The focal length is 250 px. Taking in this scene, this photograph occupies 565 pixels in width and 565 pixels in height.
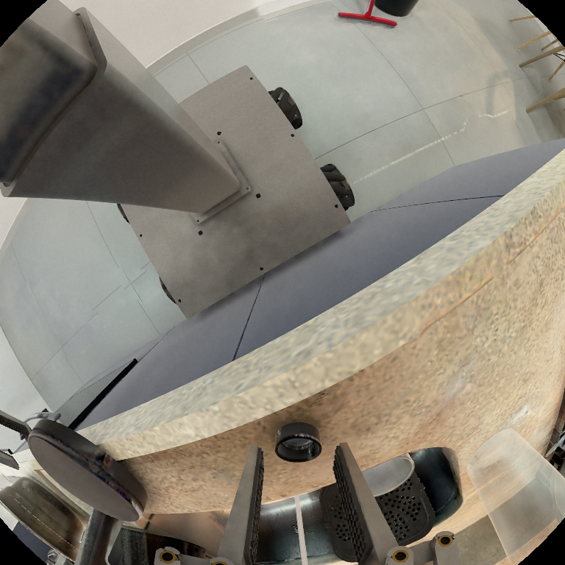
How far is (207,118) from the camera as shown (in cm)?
59.4

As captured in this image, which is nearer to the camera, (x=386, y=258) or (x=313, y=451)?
(x=313, y=451)

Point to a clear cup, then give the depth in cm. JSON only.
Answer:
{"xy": [492, 471], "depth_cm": 12.5}

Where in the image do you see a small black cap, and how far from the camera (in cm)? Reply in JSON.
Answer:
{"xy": [299, 449], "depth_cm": 14.5}

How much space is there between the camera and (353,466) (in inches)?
4.06

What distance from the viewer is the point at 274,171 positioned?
2.066ft

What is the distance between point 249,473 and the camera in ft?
0.329

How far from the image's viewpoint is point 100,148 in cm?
15.8

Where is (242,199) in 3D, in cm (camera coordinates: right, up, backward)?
(-10.7, 22.3, -64.6)

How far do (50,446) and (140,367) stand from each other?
1.550 feet

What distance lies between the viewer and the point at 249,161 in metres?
0.624

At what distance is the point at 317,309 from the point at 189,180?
0.286 m

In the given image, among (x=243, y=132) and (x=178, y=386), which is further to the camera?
(x=243, y=132)

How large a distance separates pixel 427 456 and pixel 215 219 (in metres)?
0.729

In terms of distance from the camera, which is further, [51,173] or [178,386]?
[178,386]

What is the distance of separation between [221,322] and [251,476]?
436 millimetres

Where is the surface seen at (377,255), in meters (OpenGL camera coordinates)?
(0.136, 0.039, -0.347)

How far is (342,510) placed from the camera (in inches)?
12.19

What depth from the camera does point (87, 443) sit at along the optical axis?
0.140 metres

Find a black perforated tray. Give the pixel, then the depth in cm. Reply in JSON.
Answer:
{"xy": [424, 515], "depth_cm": 23.1}
